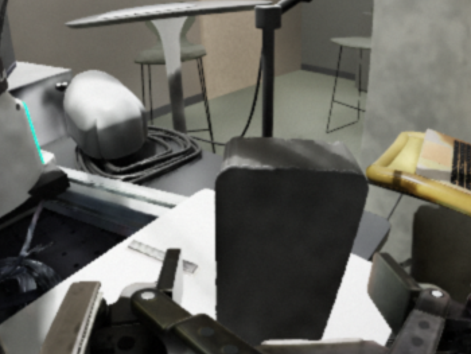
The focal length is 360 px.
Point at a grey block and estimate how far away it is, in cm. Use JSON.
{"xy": [268, 261], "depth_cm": 13.5}
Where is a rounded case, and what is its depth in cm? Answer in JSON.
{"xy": [115, 123], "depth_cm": 46.7}
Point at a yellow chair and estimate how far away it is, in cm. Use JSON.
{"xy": [405, 152], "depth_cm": 86.1}
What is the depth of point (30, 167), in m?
0.340
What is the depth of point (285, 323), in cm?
15.8
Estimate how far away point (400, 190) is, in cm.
72.5
